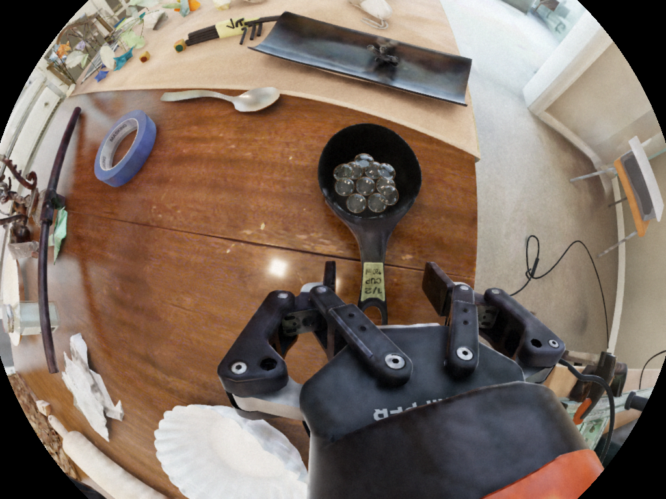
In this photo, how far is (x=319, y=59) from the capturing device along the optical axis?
230mm

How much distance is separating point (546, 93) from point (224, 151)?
1918 mm

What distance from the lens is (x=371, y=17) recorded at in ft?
0.859

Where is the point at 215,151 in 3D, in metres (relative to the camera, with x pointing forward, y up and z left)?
(0.223, 0.105, 0.126)

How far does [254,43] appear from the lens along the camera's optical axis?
0.252 metres

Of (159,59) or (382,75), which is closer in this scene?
(382,75)

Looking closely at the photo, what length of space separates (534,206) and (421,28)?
1243 millimetres

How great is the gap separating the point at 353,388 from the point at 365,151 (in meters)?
0.198

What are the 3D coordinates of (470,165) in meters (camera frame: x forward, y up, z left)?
(0.218, 0.090, -0.147)

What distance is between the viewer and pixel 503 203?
1007 millimetres

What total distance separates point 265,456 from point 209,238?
0.749 ft

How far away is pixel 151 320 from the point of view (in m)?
0.196

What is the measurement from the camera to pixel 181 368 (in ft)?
0.620

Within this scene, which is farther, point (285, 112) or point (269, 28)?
point (269, 28)

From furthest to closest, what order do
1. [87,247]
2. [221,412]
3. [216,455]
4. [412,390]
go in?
[87,247], [216,455], [221,412], [412,390]

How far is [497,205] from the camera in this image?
1005 mm

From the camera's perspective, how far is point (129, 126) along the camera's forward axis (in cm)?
22.3

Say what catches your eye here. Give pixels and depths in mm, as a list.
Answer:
- blue tape roll (145, 145): 213 mm
- white crumpled paper (106, 401): 177 mm
- dark curved tray (347, 47): 228 mm
